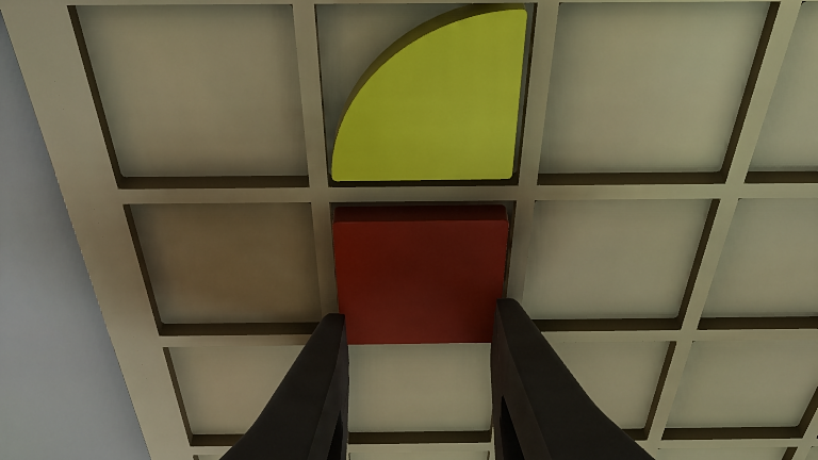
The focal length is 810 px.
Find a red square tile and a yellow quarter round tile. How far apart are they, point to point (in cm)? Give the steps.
Red square tile: pixel (408, 294), depth ≈ 12.3 cm
Yellow quarter round tile: pixel (456, 78), depth ≈ 10.2 cm
Offset across the image ≈ 2.9 cm
Depth offset = 12.3 - 10.2 = 2.1 cm
Total distance = sqrt(offset across the image^2 + depth offset^2) = sqrt(2.9^2 + 2.1^2) = 3.6 cm
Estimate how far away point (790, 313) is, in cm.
13.5
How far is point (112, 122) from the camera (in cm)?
11.0
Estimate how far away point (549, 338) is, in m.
0.134
